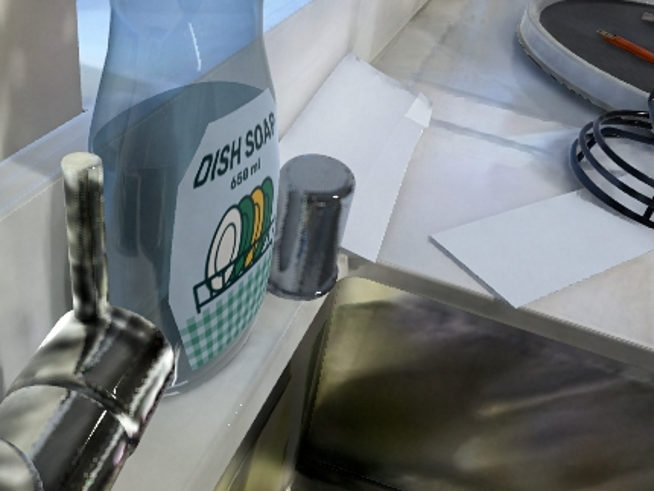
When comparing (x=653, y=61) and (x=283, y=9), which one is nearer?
(x=283, y=9)

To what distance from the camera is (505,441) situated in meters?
0.47

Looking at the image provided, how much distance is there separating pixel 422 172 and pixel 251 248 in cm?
24.3

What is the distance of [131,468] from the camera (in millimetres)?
287

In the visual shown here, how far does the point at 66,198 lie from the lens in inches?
8.27

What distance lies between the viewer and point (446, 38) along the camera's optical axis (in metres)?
0.79

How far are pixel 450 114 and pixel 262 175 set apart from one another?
0.36 metres

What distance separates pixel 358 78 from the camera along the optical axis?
57.5 centimetres

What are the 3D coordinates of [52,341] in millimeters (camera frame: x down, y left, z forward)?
(29, 83, 227)

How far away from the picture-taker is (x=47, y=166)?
10.51 inches

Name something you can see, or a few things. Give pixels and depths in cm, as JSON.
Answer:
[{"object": "tap", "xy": [87, 348], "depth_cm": 22.2}]

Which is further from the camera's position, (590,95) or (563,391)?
(590,95)

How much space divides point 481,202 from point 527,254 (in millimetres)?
64

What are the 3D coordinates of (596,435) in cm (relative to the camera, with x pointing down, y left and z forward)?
(11.8, -16.8, 44.2)

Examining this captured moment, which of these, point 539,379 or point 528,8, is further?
point 528,8

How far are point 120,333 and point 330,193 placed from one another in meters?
0.16

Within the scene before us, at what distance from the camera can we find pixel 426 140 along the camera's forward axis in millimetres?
573

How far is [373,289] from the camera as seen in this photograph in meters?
0.44
